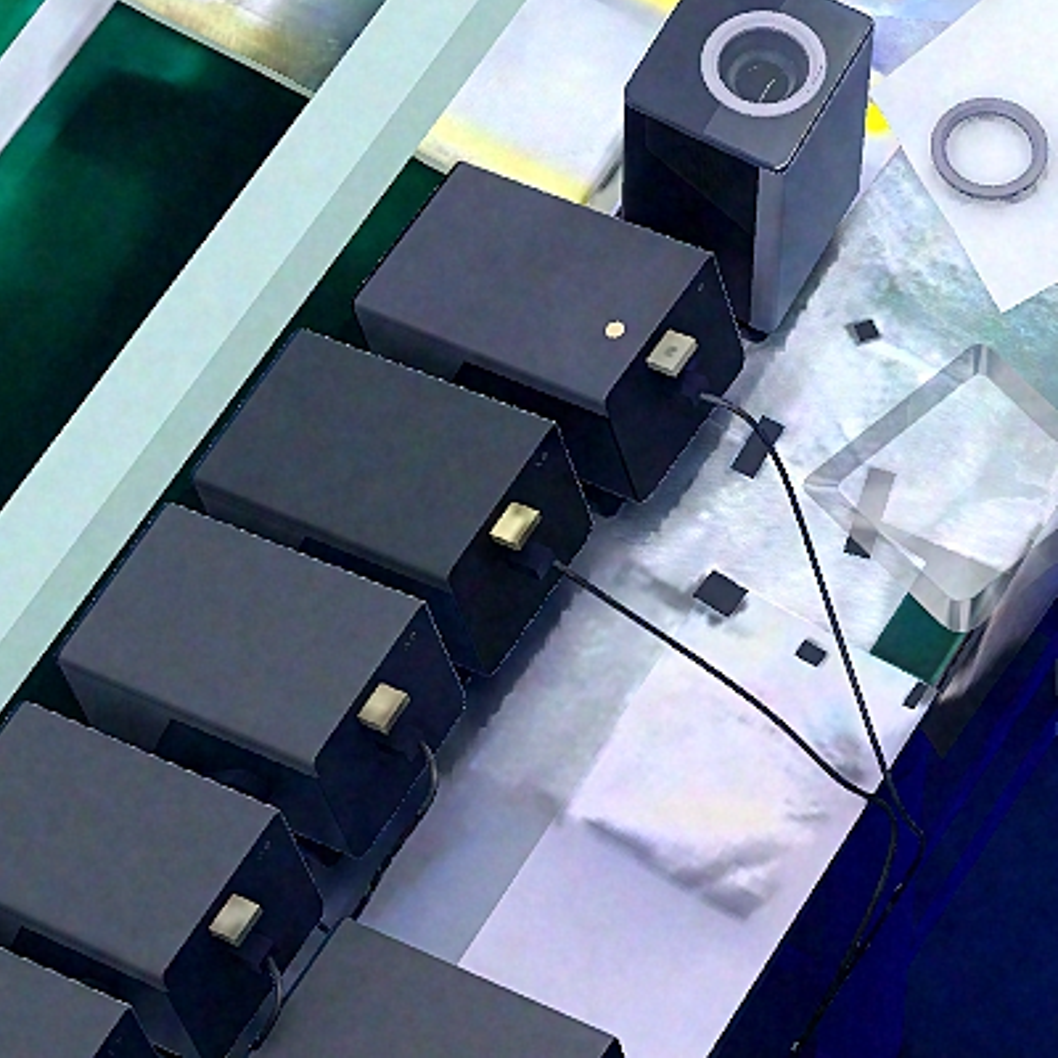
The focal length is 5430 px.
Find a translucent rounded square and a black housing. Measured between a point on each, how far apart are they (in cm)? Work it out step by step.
Translucent rounded square: at (972, 503), depth ≈ 385.9 cm
Black housing: at (768, 162), depth ≈ 369.3 cm
Offset in the image plane ≈ 28.5 cm
Depth offset = 385.9 - 369.3 = 16.6 cm
Straight-line distance = √(offset in the image plane² + depth offset²) = √(28.5² + 16.6²) = 33.0 cm
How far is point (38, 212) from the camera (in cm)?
401.1
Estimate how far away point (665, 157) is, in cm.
375.7
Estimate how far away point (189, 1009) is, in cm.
354.9
